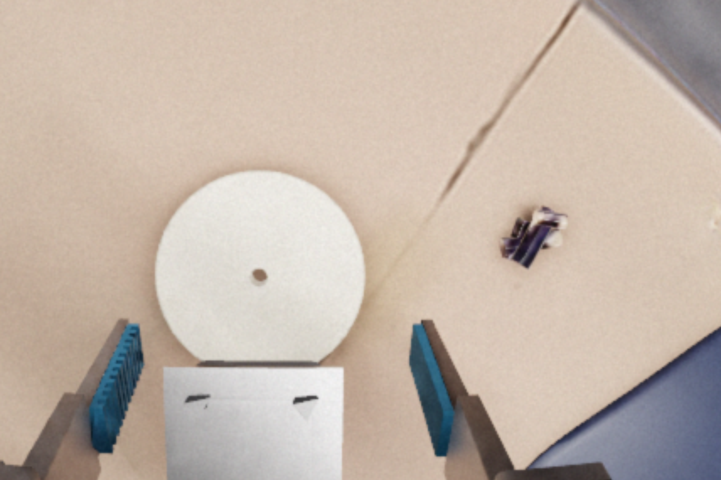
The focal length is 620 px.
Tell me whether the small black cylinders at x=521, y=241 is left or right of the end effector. Right.
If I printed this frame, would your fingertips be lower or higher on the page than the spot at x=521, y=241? Lower.
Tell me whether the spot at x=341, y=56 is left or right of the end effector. Right.
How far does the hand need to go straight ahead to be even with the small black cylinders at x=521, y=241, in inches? 4 in.
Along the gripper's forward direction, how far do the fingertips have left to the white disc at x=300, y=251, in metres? 0.10 m.
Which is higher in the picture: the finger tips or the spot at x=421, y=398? The finger tips.
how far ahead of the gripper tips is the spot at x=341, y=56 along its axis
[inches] 6 in.
